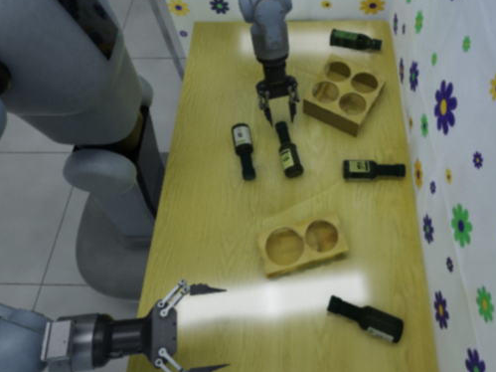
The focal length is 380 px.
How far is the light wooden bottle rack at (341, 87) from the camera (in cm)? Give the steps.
Physical size ≈ 18.4 cm
Edge pixels: (329, 125), (357, 63)
Apparent size = sqrt((357 - 329)^2 + (125 - 63)^2) = 68 px
Distance from the camera = focal length * physical size / apparent size = 380 * 18.4 / 68 = 102.8 cm
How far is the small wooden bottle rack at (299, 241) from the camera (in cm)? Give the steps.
Physical size ≈ 17.7 cm
Edge pixels: (261, 256), (342, 231)
Apparent size = sqrt((342 - 261)^2 + (256 - 231)^2) = 85 px
Distance from the camera = focal length * physical size / apparent size = 380 * 17.7 / 85 = 79.1 cm
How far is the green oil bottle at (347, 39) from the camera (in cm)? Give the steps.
Physical size ≈ 11.9 cm
Edge pixels: (330, 37), (371, 43)
Apparent size = sqrt((371 - 330)^2 + (43 - 37)^2) = 41 px
Distance from the camera = focal length * physical size / apparent size = 380 * 11.9 / 41 = 110.3 cm
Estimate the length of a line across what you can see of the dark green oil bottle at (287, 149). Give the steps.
Physical size ≈ 14.8 cm
Edge pixels: (279, 121), (295, 176)
Apparent size = sqrt((295 - 279)^2 + (176 - 121)^2) = 57 px
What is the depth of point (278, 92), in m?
0.846
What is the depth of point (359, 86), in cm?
104.9
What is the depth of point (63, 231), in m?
1.633
